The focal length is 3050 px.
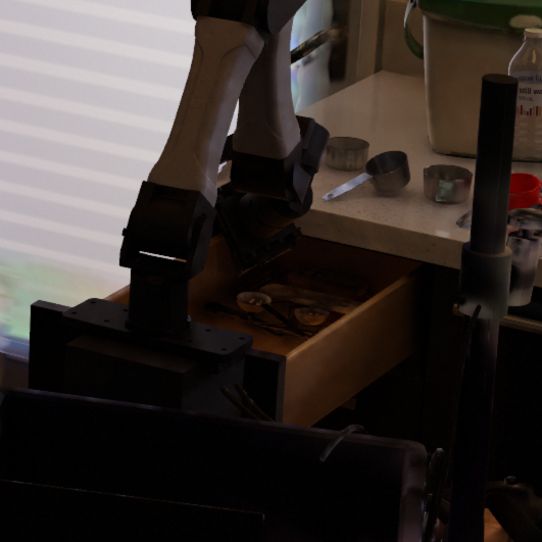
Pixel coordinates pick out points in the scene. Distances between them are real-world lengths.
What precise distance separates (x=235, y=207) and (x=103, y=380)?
45.2 cm

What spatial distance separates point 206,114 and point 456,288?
0.55m

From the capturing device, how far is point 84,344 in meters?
3.21

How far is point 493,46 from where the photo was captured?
3.85 m

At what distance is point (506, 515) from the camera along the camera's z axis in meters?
3.13

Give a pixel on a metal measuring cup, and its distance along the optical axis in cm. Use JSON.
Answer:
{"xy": [438, 181], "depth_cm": 371.5}

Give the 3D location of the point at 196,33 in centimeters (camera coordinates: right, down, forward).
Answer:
(-7.9, -25.3, 324.7)

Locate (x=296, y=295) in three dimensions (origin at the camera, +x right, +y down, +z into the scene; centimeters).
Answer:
(3.2, 3.0, 378.8)

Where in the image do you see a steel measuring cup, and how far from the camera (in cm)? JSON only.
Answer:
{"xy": [392, 168], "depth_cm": 378.2}

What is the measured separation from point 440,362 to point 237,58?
606 millimetres

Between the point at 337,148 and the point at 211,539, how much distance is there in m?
1.45

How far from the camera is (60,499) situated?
2449mm

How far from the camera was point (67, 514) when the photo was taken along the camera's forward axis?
8.035 feet

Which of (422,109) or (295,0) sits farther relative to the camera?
(422,109)

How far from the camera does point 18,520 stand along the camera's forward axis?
2.46 meters

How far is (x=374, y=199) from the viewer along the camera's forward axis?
3732 mm

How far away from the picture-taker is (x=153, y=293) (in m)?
3.18

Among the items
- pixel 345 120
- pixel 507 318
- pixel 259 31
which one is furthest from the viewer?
pixel 345 120

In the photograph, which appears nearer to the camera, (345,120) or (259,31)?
(259,31)
